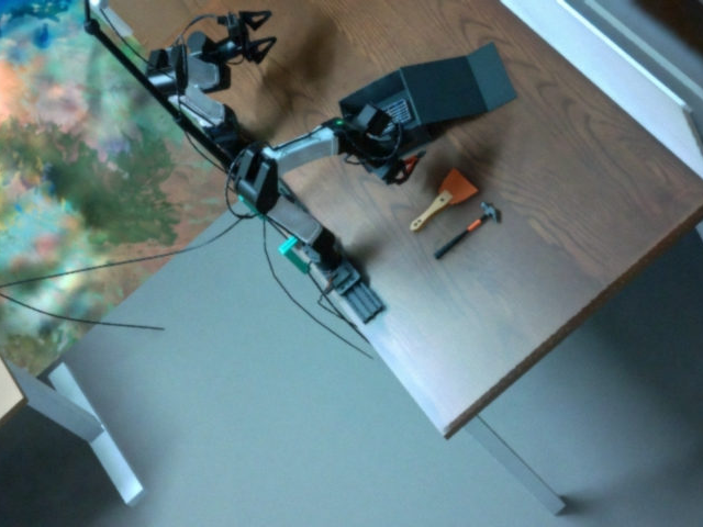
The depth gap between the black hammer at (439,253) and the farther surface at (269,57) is 0.6 meters.
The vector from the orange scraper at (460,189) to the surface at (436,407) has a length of 0.6 meters.
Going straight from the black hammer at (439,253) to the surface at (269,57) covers 0.9 meters.
